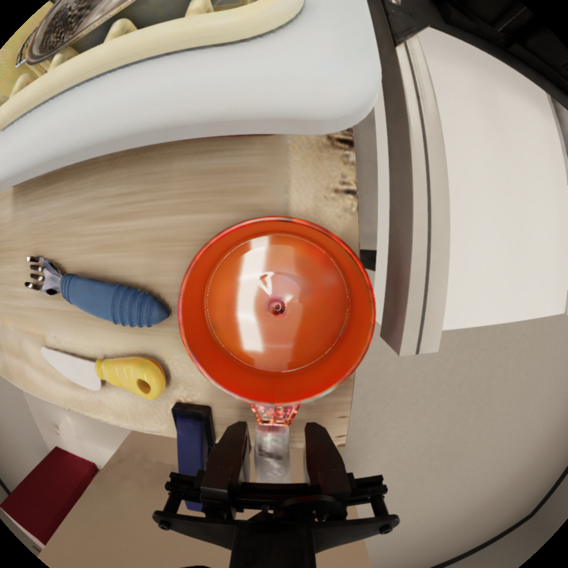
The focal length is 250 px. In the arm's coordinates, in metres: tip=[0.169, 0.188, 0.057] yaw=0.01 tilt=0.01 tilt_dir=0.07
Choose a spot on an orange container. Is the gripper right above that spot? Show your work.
Orange container: at (263, 284)
Where the gripper would land: (278, 416)
Error right in the image ≈ -0.006 m
Error up in the image ≈ 0.087 m
Image right, in the arm's axes = (cos(yaw), sin(yaw)) = (cos(0.01), sin(0.01)) = (1.000, 0.010)
Image up, in the arm's axes = (-sin(yaw), cos(yaw)) = (-0.010, 1.000)
Move = error right * image right + error up * image up = -0.006 * (1.000, 0.010) + 0.087 * (-0.010, 1.000) = (-0.007, 0.087) m
Target = tip + move = (0.169, 0.188) + (-0.007, 0.087) = (0.162, 0.275) m
Length of the move = sqrt((-0.007)^2 + 0.087^2) = 0.087 m
Lined up (within 0.02 m)? 0.087 >= 0.02, so no
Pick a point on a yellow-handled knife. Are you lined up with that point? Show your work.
Yellow-handled knife: at (148, 370)
Where the gripper would land: (278, 416)
Error right in the image ≈ -0.075 m
Error up in the image ≈ 0.038 m
Image right, in the arm's axes = (cos(yaw), sin(yaw)) = (cos(0.01), sin(0.01)) = (1.000, 0.010)
Image up, in the arm's axes = (-sin(yaw), cos(yaw)) = (-0.010, 1.000)
Move = error right * image right + error up * image up = -0.075 * (1.000, 0.010) + 0.038 * (-0.010, 1.000) = (-0.075, 0.037) m
Target = tip + move = (0.169, 0.188) + (-0.075, 0.037) = (0.094, 0.225) m
Length of the move = sqrt((-0.075)^2 + 0.037^2) = 0.084 m
Lined up (within 0.02 m)? 0.084 >= 0.02, so no
